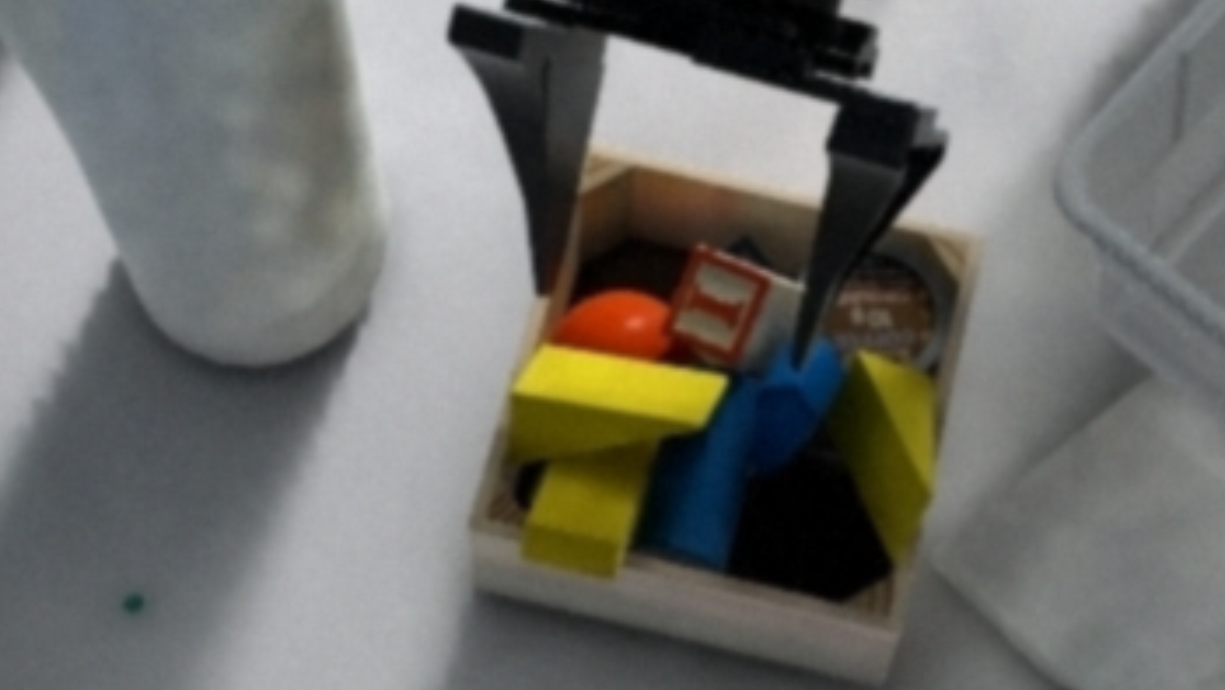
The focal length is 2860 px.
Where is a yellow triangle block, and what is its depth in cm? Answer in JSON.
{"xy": [890, 422], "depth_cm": 86.1}
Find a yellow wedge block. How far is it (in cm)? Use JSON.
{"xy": [673, 401], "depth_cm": 85.4}
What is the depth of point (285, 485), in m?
0.910
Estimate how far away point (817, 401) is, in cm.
86.4
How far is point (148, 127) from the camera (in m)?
0.763
